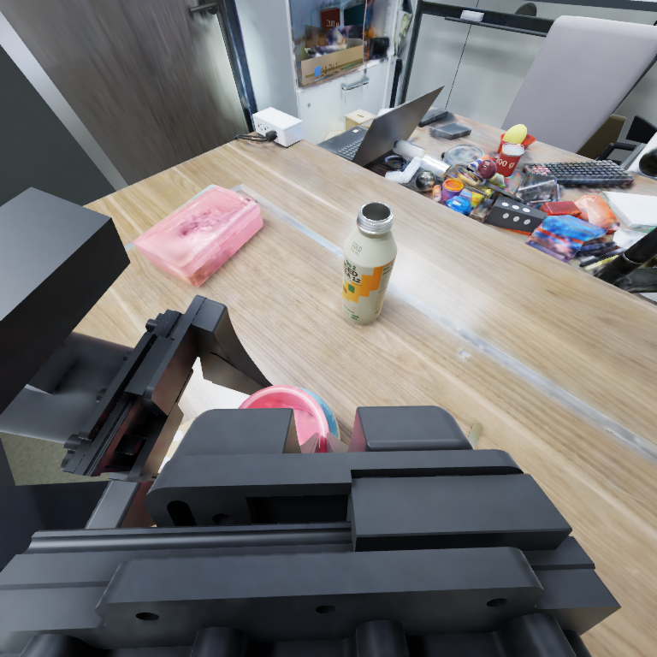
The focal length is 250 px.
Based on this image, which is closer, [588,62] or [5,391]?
[5,391]

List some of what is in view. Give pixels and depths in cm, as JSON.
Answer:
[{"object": "red tin", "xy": [512, 150], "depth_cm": 69.4}, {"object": "pink box", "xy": [216, 227], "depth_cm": 44.6}, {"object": "white bent tube", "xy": [416, 155], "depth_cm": 80.4}, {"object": "red pack", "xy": [574, 210], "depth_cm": 65.1}, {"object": "dark grey laptop", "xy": [393, 123], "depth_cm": 70.6}, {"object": "bottle", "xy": [364, 290], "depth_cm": 32.3}]

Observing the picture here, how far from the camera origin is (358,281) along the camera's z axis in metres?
0.313

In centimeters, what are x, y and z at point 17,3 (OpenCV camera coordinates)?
(-120.6, -125.9, 95.2)

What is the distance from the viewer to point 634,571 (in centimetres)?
25.0

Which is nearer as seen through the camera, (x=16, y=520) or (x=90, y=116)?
(x=16, y=520)

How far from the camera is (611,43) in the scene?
3.070ft

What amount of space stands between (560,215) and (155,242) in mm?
955

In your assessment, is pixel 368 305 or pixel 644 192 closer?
pixel 368 305

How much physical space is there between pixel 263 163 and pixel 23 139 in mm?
1388

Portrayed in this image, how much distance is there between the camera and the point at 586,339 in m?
0.379

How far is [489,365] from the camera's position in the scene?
14.23 inches

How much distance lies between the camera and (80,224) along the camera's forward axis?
8.6cm

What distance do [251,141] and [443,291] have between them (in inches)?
27.81

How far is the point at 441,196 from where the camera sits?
75.4 cm

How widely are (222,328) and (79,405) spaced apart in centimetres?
7.4

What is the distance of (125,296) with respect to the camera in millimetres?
444

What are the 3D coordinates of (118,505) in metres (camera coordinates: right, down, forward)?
(-0.078, 0.066, 0.091)
